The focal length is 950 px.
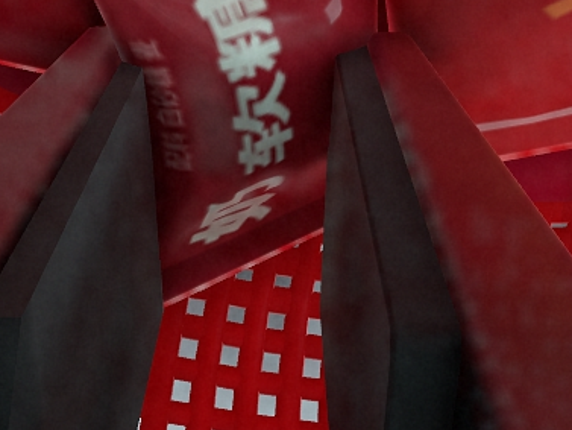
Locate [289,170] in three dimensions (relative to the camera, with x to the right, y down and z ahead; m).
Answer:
(0.000, -0.004, 0.089)

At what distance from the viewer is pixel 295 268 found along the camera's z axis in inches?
4.44

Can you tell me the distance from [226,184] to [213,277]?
0.63 inches

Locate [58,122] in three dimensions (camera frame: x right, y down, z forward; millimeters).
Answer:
(-15, -6, 62)

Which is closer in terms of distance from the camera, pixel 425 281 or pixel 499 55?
pixel 425 281

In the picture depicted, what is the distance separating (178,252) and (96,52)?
24 mm

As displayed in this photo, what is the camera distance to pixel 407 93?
0.070m

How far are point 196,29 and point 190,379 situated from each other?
46 millimetres

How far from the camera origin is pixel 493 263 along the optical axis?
45 mm

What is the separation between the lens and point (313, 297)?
11.4 centimetres

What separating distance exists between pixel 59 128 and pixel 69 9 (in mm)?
29

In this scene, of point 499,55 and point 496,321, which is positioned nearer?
point 496,321

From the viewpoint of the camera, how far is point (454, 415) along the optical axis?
4.2 centimetres

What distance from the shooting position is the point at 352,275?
0.199 feet

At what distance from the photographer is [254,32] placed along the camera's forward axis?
0.258ft

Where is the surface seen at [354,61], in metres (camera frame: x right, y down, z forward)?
(0.006, -0.013, 0.081)

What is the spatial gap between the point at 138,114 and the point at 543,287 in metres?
0.043

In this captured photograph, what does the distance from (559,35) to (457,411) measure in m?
0.051

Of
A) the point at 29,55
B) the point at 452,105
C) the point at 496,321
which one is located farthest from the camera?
the point at 29,55

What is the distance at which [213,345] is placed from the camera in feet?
0.361

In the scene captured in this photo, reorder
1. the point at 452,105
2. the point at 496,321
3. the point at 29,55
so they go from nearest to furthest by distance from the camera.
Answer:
the point at 496,321 < the point at 452,105 < the point at 29,55

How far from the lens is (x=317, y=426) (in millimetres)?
110
